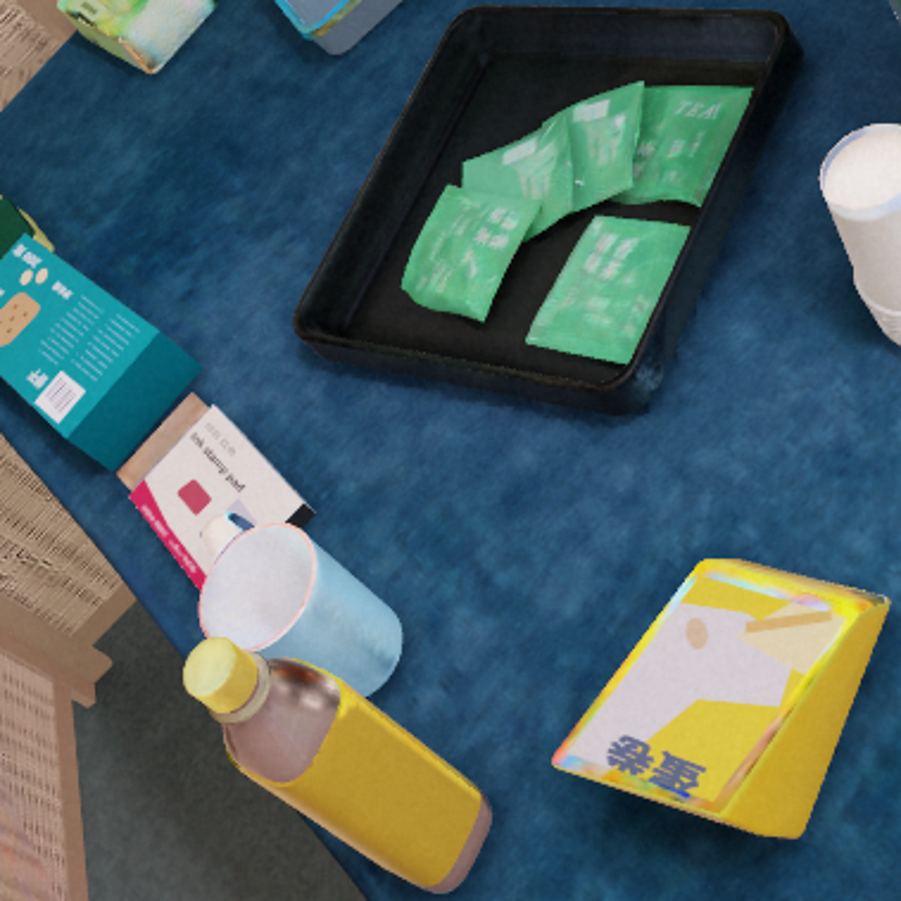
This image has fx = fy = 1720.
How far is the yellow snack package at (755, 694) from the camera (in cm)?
80.9
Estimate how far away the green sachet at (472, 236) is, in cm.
114.7
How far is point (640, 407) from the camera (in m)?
0.993
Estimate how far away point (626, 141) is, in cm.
108.0
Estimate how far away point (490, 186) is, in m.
1.136
